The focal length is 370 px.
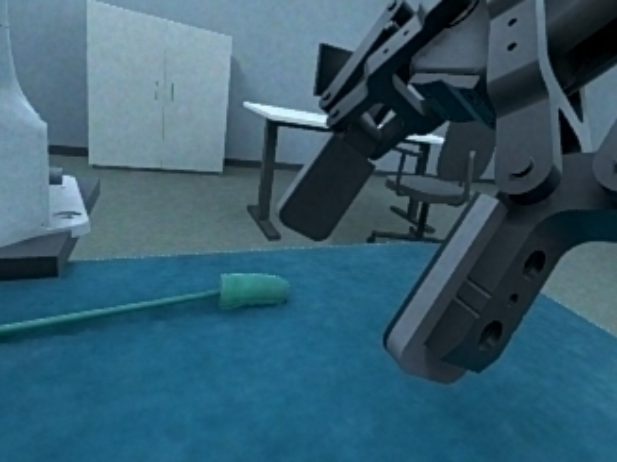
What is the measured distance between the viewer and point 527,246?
0.059m

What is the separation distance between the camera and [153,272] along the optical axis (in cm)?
32.4

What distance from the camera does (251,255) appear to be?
14.24 inches

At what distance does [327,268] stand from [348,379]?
13.9 cm

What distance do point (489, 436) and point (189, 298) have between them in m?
0.195

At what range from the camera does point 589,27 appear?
0.212 ft

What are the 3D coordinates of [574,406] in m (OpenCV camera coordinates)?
(0.159, 0.105, 0.188)

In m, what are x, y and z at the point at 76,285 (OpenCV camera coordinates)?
(-0.132, 0.032, 0.302)

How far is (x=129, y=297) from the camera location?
0.291 m

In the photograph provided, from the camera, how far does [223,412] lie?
19.9 centimetres

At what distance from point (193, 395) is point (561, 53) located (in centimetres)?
21.0

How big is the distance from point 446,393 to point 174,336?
0.518ft

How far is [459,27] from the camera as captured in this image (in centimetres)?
10.0

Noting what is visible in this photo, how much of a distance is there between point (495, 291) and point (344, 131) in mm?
95

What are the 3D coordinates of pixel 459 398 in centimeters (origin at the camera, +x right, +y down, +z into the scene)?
(8.9, 9.4, 19.8)

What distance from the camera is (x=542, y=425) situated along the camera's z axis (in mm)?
178

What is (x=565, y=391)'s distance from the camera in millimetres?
199
